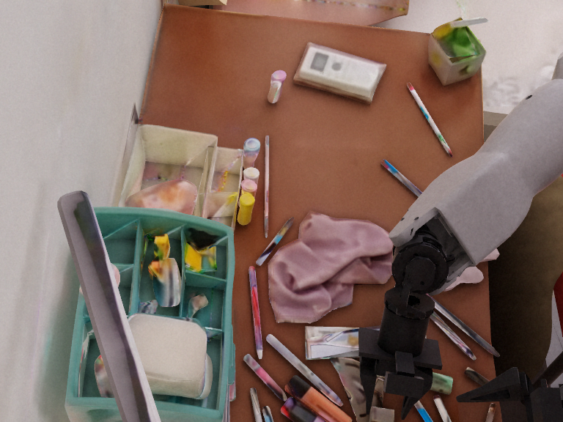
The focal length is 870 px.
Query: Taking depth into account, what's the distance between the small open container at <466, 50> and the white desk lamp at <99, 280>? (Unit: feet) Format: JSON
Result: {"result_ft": 3}
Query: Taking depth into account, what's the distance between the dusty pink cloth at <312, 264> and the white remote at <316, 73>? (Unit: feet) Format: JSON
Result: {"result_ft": 1}
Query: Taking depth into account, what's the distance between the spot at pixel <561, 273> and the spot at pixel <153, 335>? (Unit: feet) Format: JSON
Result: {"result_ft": 2}
